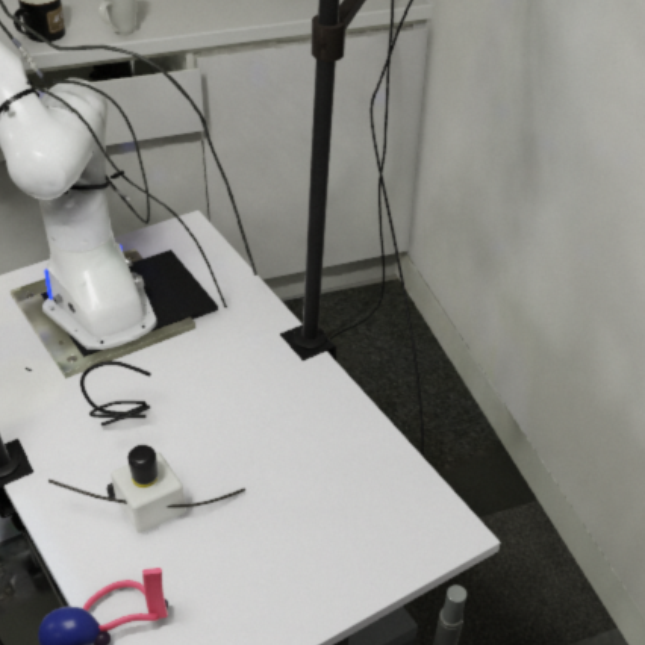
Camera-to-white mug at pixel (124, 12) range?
About 2.37m.
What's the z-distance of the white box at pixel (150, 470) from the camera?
About 1.50m.
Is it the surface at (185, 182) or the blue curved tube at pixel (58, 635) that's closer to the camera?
The blue curved tube at pixel (58, 635).
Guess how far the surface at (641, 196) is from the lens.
About 1.89m.
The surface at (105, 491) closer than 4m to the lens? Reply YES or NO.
YES.
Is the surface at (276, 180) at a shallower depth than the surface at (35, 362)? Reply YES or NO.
NO.
